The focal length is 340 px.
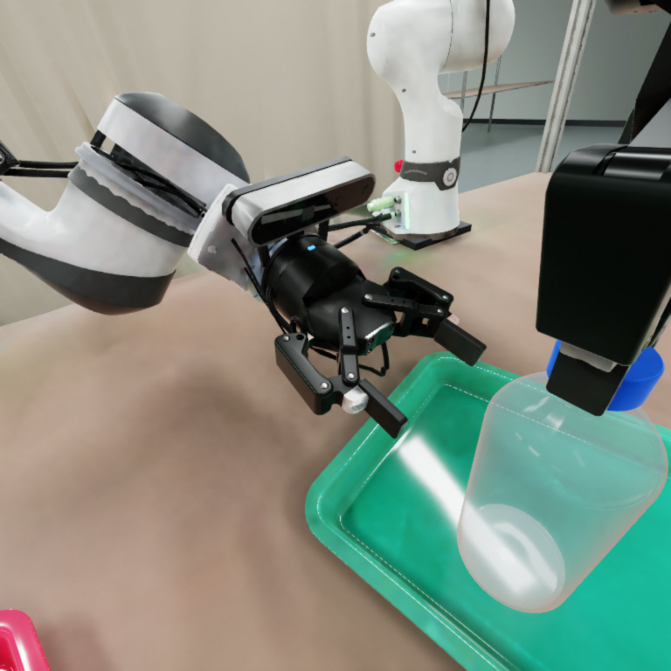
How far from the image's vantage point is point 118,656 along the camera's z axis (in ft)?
0.79

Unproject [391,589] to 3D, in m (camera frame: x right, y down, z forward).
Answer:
(0.038, 0.173, 0.230)

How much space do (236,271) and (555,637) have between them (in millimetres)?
345

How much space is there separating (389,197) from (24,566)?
0.81 metres

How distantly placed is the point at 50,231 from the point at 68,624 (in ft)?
0.98

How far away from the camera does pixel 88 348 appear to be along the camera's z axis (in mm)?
569

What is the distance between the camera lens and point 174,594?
26.9cm

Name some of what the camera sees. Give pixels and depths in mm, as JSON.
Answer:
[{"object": "clear plastic bottle", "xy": [564, 466], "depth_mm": 149}]

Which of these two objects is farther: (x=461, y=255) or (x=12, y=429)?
(x=461, y=255)

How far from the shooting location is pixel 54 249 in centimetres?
24.9

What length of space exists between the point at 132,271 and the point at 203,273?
0.52 meters

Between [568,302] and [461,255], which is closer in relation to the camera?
[568,302]

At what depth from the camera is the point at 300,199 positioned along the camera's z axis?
0.724ft

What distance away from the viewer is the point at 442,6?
0.54m

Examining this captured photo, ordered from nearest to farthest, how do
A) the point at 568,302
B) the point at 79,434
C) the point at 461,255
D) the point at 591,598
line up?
the point at 568,302
the point at 591,598
the point at 79,434
the point at 461,255

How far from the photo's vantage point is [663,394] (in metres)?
0.37

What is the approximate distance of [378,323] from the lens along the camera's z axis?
25.7cm

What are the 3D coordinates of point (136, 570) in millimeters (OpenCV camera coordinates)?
(-169, 200, 286)
